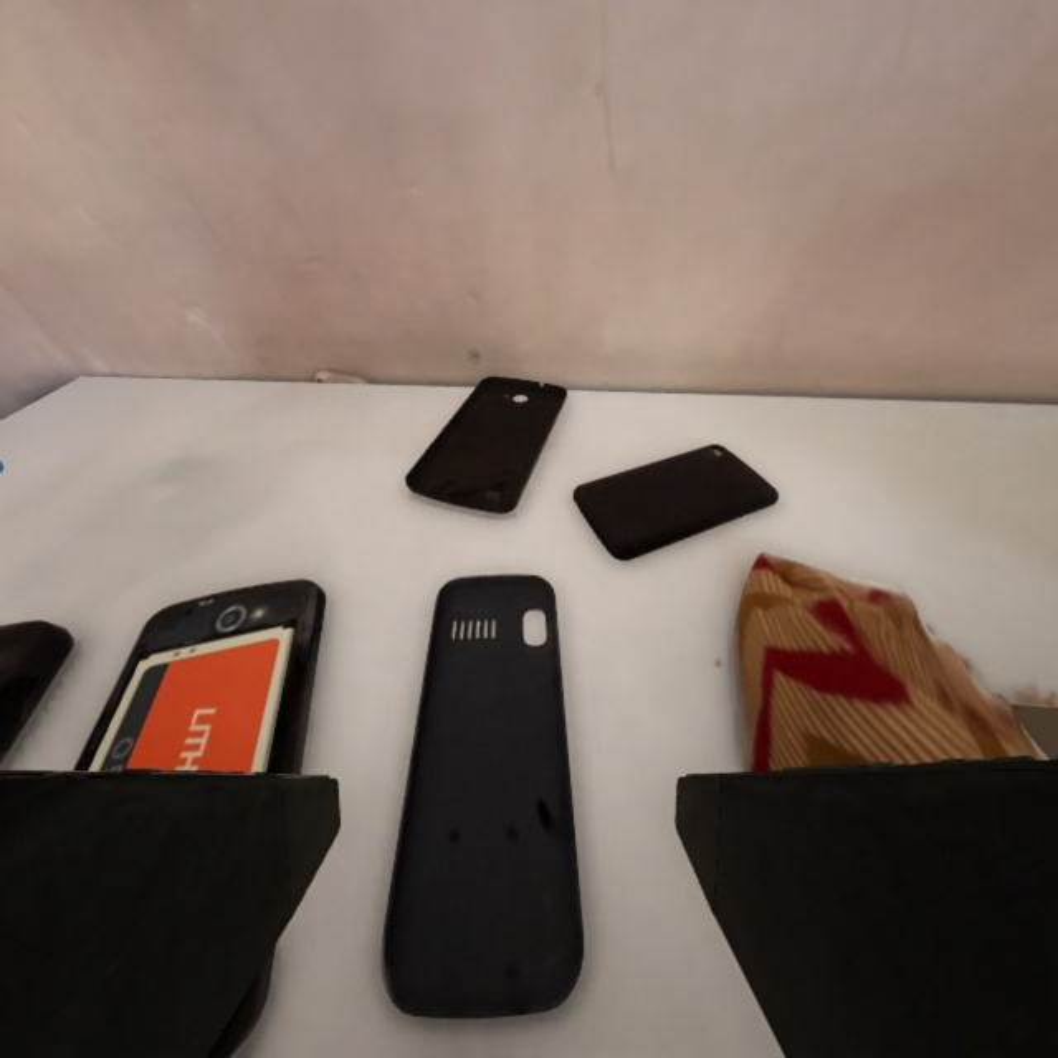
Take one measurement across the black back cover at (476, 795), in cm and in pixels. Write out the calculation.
Physical span ≈ 5.3 cm
Edge pixels: (405, 795), (571, 795)
Span in pixels = 571 - 405 = 166 px
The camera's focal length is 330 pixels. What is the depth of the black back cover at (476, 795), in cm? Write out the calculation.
Distance = focal length × physical span / span in pixels = 330 × 5.3 / 166 = 10.5 cm
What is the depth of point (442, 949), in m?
0.09
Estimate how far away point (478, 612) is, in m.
0.14
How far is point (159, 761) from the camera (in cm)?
10.5
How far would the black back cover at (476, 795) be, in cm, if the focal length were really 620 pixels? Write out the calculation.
Distance = focal length × physical span / span in pixels = 620 × 5.3 / 166 = 19.8 cm
